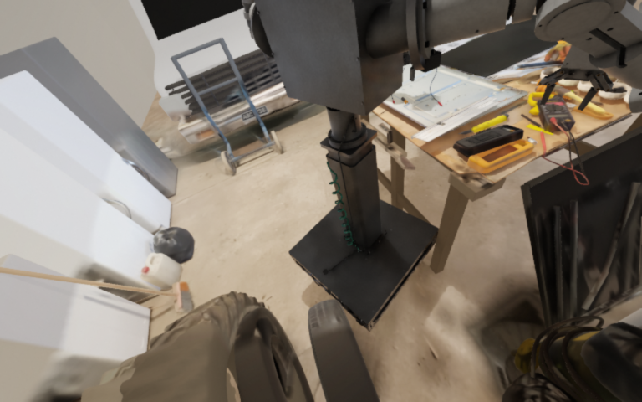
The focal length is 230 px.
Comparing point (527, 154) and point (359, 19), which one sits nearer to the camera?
point (359, 19)

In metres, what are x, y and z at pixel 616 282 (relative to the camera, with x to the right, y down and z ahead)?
(1.466, 0.404, 1.134)

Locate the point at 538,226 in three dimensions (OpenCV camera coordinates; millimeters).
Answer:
(899, 105, 944)

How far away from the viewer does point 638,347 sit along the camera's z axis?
0.690 m

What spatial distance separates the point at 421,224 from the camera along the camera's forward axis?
1226 mm

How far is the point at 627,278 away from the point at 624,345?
2.436 ft

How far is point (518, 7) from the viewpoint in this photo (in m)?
0.341

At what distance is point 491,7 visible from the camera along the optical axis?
34.9 cm

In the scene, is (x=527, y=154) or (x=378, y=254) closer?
(x=527, y=154)

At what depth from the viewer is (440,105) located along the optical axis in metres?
1.016

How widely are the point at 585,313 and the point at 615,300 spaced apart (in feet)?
0.545

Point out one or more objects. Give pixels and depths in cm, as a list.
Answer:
- yellow-orange holster [522,144]: 78.8 cm
- yellow utility knife [486,124]: 89.7 cm
- long silver metal strip [465,116]: 90.2 cm
- dark metal strip [533,64]: 100.7 cm
- clamp multimeter [549,116]: 81.7 cm

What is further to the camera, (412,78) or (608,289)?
(608,289)

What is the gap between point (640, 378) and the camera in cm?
65.1

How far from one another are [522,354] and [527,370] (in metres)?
0.069

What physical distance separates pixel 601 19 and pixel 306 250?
120.6cm

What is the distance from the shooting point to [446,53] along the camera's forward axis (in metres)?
1.403

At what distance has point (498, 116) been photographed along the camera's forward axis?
0.907m
